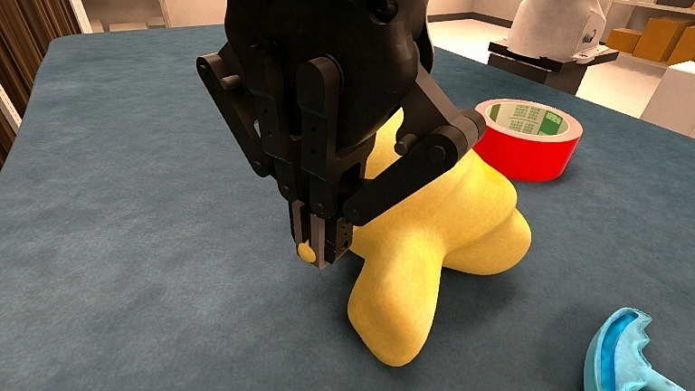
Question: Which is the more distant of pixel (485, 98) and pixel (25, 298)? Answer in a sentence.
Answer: My answer is pixel (485, 98).

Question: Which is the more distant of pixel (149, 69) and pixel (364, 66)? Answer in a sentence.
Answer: My answer is pixel (149, 69).

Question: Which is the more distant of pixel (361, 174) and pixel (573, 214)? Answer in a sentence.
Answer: My answer is pixel (573, 214).

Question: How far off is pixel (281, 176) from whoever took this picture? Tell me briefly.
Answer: Maybe 15.7 cm.

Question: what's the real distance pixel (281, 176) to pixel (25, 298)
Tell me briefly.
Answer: Around 20.1 cm, point to point.

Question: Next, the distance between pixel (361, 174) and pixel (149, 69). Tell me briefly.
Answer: Looks like 58.4 cm.

